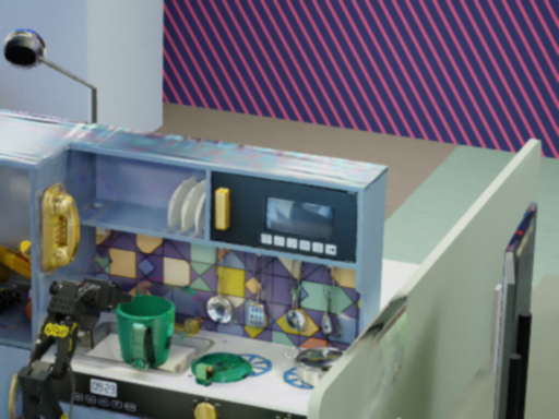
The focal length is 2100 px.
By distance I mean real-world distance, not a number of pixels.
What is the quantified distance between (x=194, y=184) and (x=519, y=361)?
2.089 ft

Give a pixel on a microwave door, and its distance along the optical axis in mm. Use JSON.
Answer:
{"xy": [294, 219], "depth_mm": 3429}

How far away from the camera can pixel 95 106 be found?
13.670ft

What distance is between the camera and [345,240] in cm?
339.7

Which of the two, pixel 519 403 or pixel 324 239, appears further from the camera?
pixel 519 403

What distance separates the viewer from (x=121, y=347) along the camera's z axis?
11.587ft

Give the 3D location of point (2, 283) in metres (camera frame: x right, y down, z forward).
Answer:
(-0.496, 0.132, 3.771)

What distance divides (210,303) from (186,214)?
0.189 meters

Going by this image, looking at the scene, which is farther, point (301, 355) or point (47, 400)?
point (301, 355)

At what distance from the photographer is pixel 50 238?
3.487 metres

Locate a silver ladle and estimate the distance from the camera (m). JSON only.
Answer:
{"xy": [296, 315], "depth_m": 3.592}

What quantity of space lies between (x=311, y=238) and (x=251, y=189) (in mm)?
127

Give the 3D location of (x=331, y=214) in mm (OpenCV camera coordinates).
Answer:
(84, 8, 3401)

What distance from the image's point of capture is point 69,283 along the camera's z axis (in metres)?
3.325

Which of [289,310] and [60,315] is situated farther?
[289,310]

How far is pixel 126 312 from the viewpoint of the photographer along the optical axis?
3.563 metres

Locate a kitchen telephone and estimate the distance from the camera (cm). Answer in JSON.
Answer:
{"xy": [58, 229], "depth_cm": 350.8}

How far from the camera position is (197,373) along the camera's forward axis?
347.2 cm

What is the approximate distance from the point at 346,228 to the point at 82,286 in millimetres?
435

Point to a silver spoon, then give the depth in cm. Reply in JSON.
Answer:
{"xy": [328, 323], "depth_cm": 356.5}

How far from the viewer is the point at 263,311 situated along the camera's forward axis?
11.804ft

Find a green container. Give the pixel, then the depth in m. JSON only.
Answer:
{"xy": [143, 335], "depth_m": 3.465}

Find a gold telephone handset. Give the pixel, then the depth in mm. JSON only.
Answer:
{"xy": [64, 259], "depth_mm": 3510}
